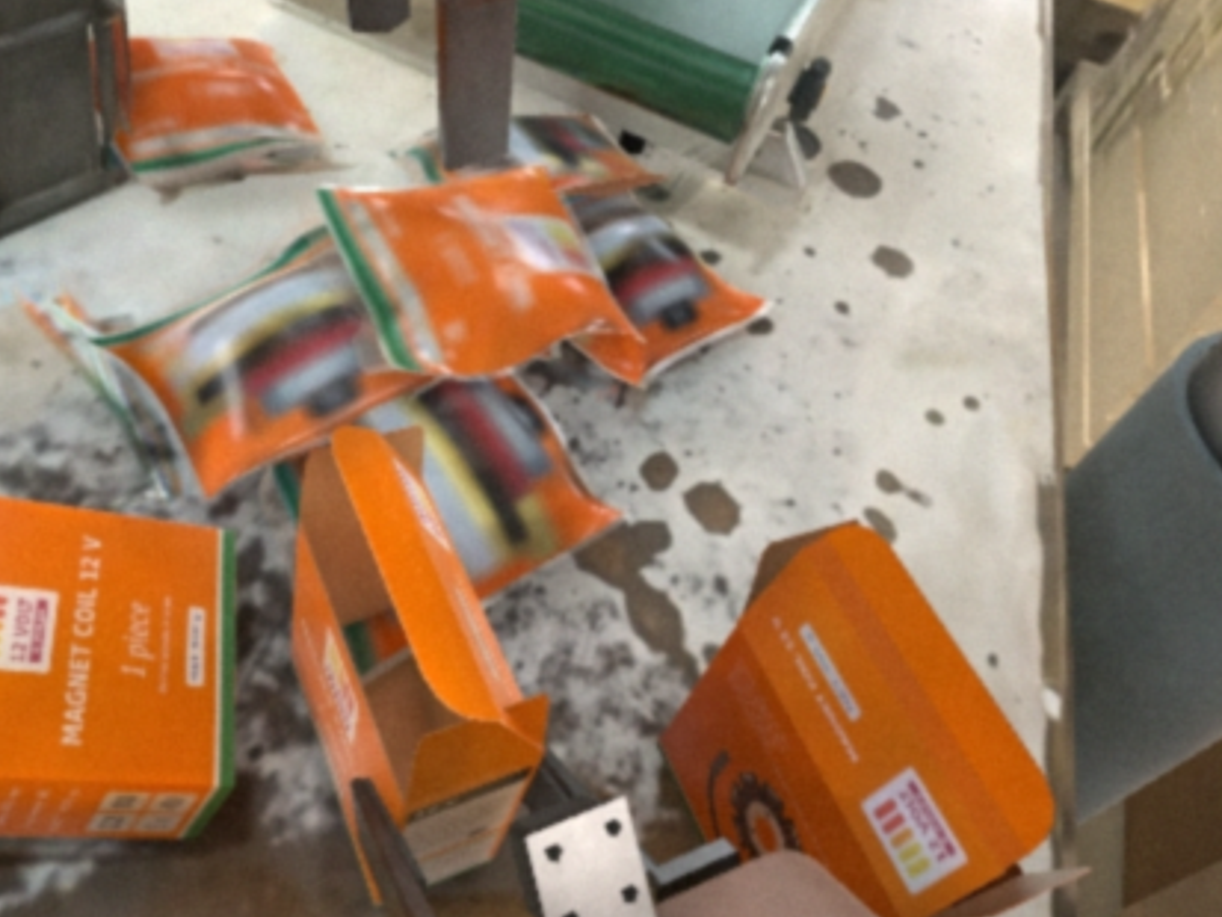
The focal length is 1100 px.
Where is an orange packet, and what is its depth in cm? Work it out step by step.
Position in the image: (457, 312)
Opposite edges: (328, 287), (596, 261)
Size in pixels = √((596 - 328)² + (287 - 261)²) = 269 px
Actual size ≈ 13.4 cm
Depth = focal length · actual size / size in pixels = 1100 · 13.4 / 269 = 54.8 cm
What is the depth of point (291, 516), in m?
0.48
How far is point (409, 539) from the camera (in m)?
0.33
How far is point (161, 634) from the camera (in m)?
0.39
